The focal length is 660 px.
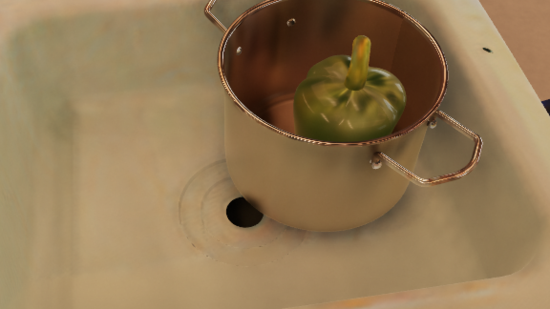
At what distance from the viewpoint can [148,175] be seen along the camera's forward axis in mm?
319

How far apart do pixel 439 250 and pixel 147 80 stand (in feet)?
0.555

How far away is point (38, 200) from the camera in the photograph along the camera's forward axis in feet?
0.984

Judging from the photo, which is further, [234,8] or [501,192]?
[234,8]

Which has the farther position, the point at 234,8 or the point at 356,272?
the point at 234,8

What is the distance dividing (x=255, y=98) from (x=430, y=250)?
0.115m

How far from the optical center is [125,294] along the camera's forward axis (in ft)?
0.911

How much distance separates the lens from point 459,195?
30.3 centimetres

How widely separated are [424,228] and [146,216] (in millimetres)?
128

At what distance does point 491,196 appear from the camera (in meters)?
0.278

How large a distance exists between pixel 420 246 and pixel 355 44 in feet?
0.319

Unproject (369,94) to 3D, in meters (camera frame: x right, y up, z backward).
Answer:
(0.039, 0.025, -0.275)

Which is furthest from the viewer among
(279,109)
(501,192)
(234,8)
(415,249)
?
(279,109)

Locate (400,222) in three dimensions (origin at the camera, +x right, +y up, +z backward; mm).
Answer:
(58, -32, -308)

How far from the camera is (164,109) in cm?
34.8

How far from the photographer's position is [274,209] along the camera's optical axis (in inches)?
11.49

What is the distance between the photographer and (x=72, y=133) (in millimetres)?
334

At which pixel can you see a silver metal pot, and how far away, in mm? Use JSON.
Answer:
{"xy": [288, 183], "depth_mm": 274}
